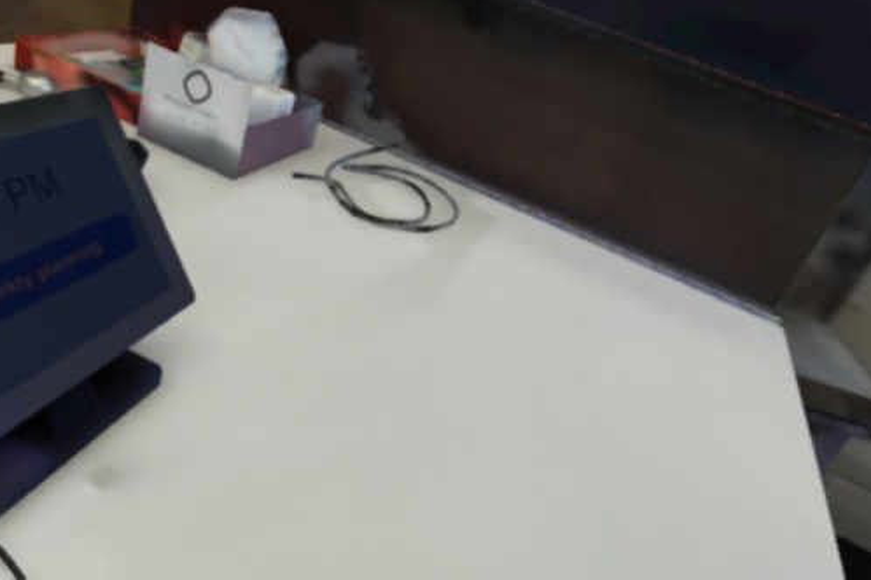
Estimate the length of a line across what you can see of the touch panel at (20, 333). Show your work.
True size ≈ 24.7 cm
Edges: (20, 100), (20, 499)
Apparent size = 499 − 100 = 399 px
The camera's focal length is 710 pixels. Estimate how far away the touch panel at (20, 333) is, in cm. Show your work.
Distance from the camera = focal length × true size / apparent size = 710 × 24.7 / 399 = 44.0 cm
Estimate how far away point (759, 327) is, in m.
1.004
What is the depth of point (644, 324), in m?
0.898
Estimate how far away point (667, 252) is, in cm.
106.3
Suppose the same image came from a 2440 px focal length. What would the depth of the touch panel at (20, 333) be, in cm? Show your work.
Distance from the camera = focal length × true size / apparent size = 2440 × 24.7 / 399 = 151.0 cm
